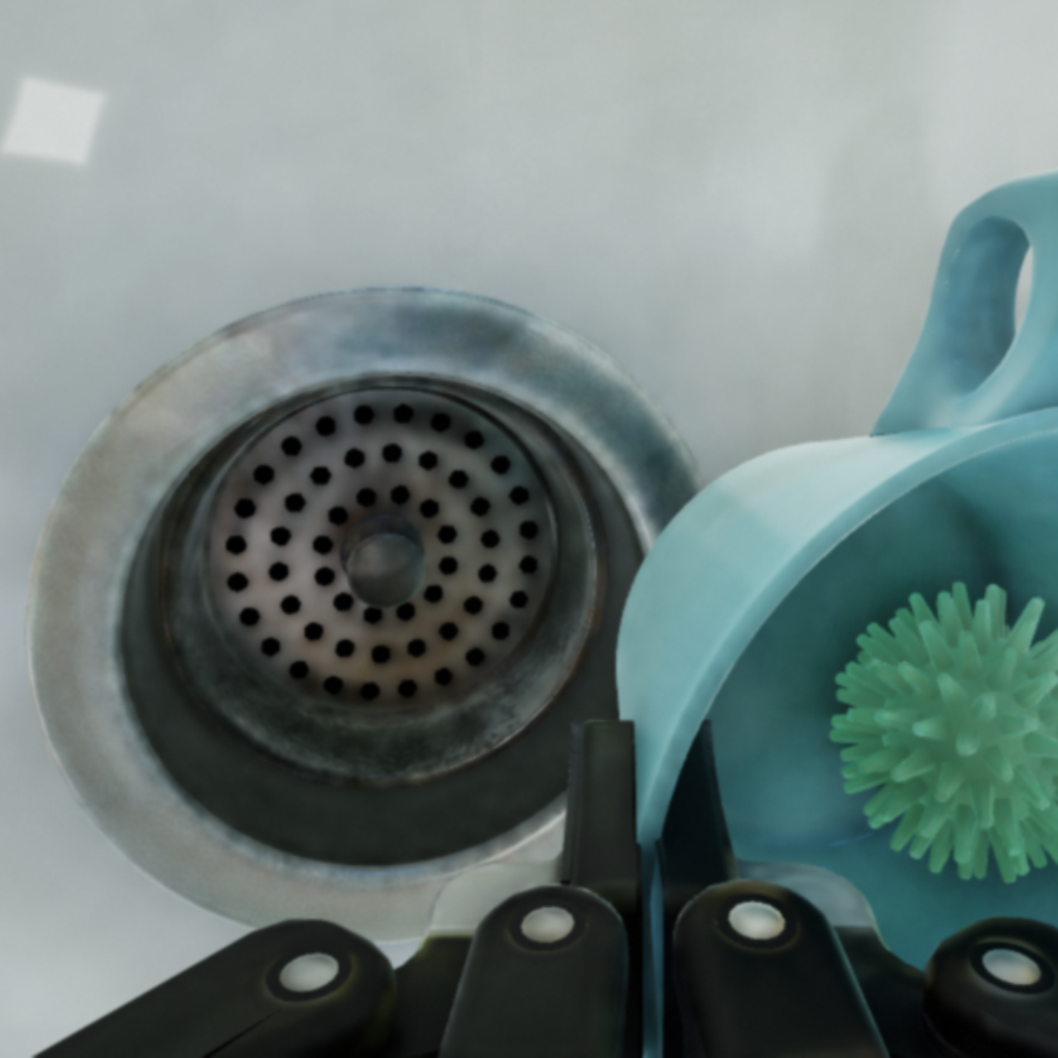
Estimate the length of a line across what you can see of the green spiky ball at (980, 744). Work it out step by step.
Actual size: about 3.9 cm
Edge pixels: (970, 877), (993, 584)
Size in the image = sqrt((993 - 970)^2 + (877 - 584)^2) = 294 px
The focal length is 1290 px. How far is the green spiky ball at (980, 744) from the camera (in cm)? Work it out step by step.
Distance from the camera = focal length * actual size / size in the image = 1290 * 3.9 / 294 = 17.1 cm
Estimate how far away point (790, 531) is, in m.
0.127
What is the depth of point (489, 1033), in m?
0.090
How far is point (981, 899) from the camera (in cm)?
18.4
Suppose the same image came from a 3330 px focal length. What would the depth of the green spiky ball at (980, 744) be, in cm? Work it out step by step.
Distance from the camera = focal length * actual size / size in the image = 3330 * 3.9 / 294 = 44.2 cm
